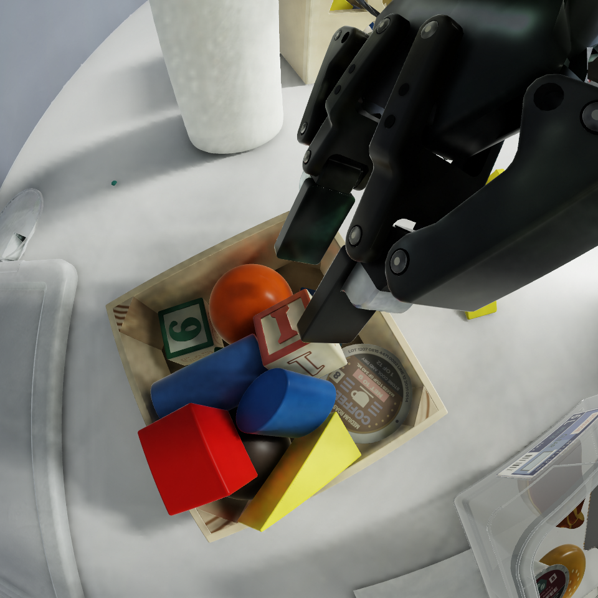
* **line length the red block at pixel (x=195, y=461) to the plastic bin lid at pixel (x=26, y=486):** 21 cm.
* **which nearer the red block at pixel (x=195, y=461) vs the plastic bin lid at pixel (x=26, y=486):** The red block.
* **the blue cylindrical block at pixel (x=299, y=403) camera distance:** 13 cm.
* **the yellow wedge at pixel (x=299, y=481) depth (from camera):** 12 cm.
